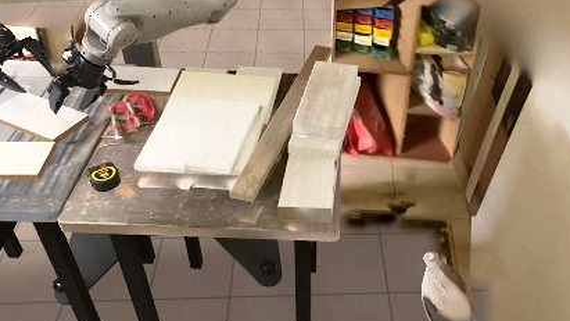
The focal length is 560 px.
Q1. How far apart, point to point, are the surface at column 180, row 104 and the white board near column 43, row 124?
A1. 0.35 m.

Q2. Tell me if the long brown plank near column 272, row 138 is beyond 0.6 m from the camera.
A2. Yes.

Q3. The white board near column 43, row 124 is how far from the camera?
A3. 1.54 m.

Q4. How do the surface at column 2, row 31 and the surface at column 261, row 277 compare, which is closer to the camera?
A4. The surface at column 2, row 31.

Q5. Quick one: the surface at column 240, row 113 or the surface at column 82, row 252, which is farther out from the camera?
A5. The surface at column 82, row 252.

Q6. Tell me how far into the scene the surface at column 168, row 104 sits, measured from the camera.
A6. 1.55 m.

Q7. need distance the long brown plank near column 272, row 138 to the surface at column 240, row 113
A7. 0.15 m.

